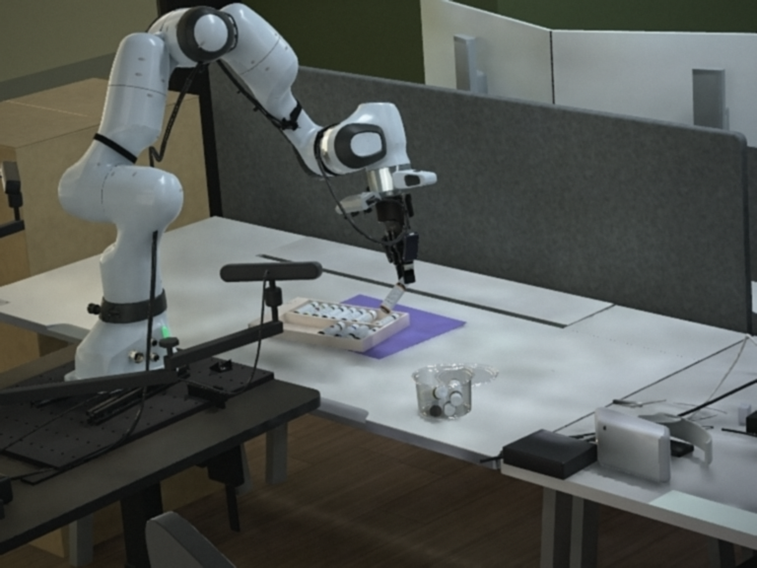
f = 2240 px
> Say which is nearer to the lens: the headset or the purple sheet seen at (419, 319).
The headset, it seems.
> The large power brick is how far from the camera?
Roughly 12.6 feet from the viewpoint.
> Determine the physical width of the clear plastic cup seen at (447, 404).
0.3 feet
